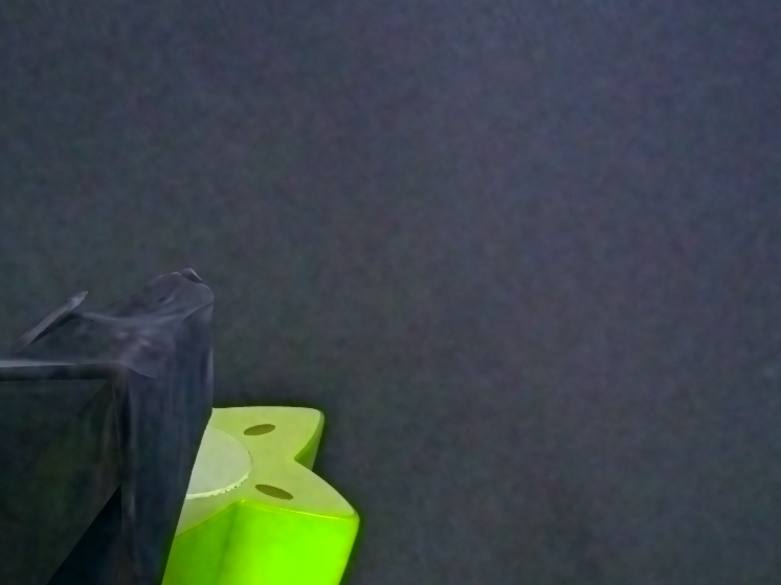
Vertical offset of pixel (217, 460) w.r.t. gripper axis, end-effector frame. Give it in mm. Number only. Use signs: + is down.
54
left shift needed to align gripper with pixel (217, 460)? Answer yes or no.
yes
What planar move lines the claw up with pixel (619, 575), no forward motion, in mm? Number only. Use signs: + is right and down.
18, 83
